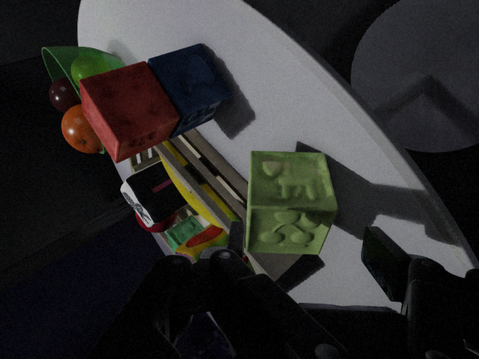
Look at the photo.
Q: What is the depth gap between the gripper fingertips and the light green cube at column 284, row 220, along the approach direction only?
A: ~14 mm
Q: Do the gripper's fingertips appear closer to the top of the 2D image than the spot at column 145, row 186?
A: no
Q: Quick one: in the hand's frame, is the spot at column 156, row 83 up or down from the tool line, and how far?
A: 89 mm up
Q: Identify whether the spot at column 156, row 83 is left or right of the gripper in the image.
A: left
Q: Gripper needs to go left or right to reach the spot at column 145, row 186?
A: left
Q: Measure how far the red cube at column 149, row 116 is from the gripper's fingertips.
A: ~143 mm
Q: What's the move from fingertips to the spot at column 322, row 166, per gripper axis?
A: 21 mm to the right, 31 mm up, 42 mm forward
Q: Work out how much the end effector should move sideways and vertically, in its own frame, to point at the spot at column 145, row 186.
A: 174 mm to the left, 38 mm down
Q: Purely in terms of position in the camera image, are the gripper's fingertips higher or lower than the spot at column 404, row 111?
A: lower
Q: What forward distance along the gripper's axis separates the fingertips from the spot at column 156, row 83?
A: ~82 mm
